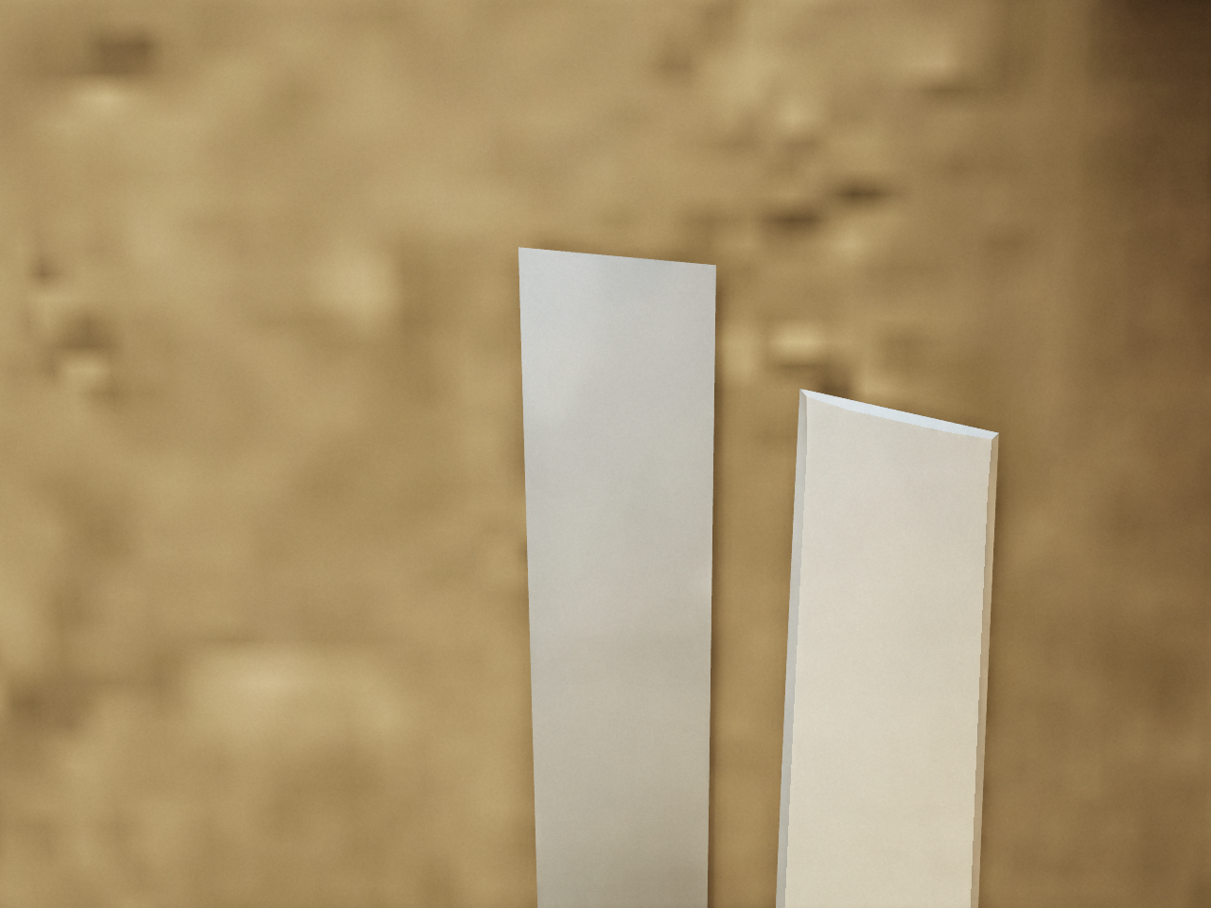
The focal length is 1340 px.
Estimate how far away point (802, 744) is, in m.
0.179
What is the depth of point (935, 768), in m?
0.179
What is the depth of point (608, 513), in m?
0.172
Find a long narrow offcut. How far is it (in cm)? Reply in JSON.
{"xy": [624, 522], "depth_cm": 17.2}
